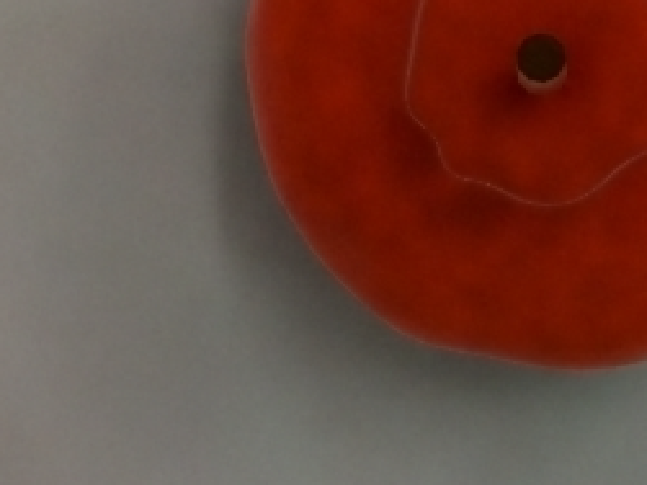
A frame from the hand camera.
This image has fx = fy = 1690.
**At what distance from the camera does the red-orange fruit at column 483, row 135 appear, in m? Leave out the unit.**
0.192

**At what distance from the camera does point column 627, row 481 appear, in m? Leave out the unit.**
0.274

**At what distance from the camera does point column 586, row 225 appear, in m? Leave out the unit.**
0.206

